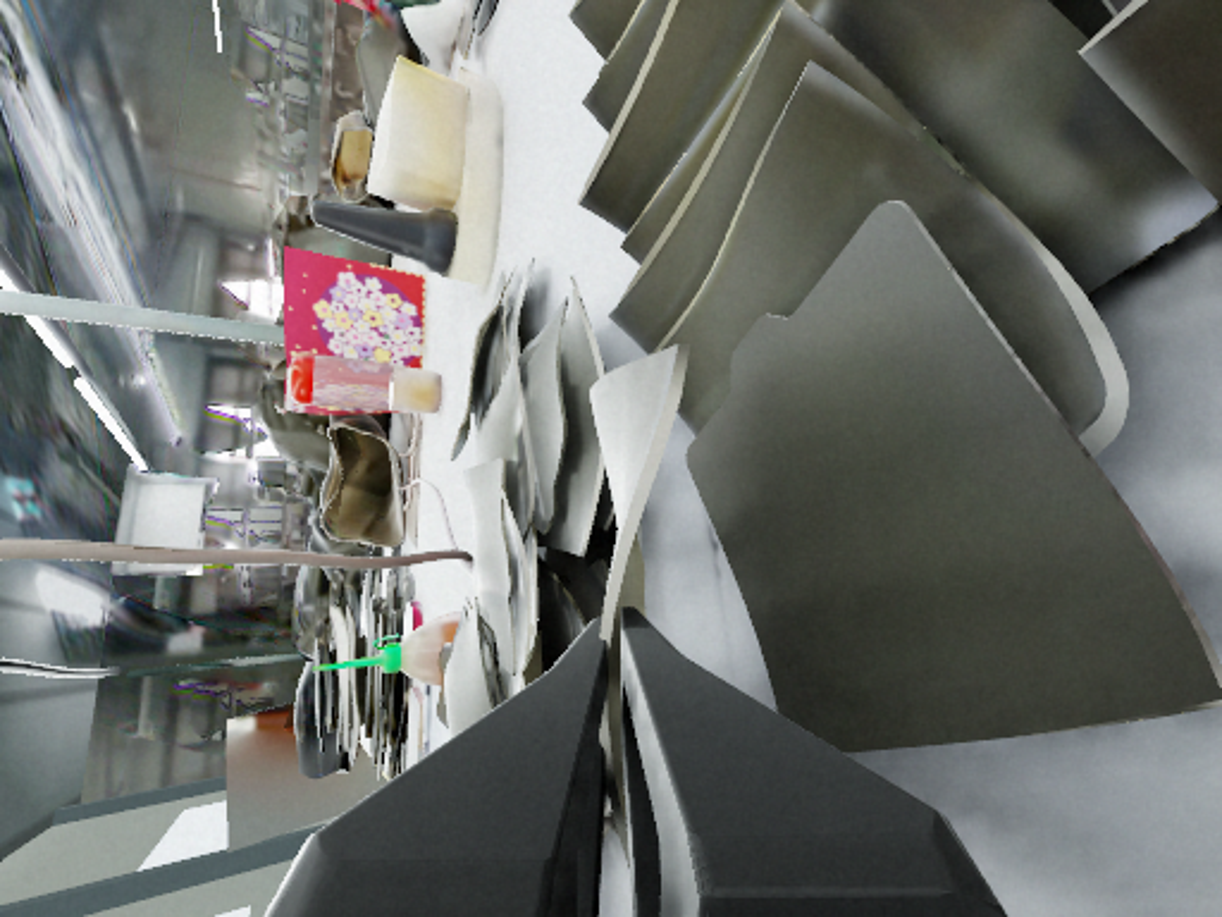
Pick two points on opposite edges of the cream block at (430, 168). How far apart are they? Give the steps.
Real size ≈ 13.2 cm
Edge pixels: (372, 158), (503, 181)
Size in pixels = sqrt((503 - 372)^2 + (181 - 158)^2) = 133 px
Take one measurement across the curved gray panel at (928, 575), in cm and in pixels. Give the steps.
Real size ≈ 13.3 cm
Edge pixels: (749, 329), (1043, 732)
Size in pixels = sqrt((1043 - 749)^2 + (732 - 329)^2) = 499 px
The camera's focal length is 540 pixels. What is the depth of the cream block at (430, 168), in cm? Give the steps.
Depth = focal length * real size / size in pixels = 540 * 13.2 / 133 = 53.6 cm
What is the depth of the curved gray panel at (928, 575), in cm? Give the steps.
Depth = focal length * real size / size in pixels = 540 * 13.3 / 499 = 14.4 cm
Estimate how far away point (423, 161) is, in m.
0.535
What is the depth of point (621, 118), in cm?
21.3
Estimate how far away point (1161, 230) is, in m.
0.111
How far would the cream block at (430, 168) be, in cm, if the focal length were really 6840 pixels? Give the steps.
Depth = focal length * real size / size in pixels = 6840 * 13.2 / 133 = 678.9 cm
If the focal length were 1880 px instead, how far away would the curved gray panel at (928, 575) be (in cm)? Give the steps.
Depth = focal length * real size / size in pixels = 1880 * 13.3 / 499 = 50.1 cm
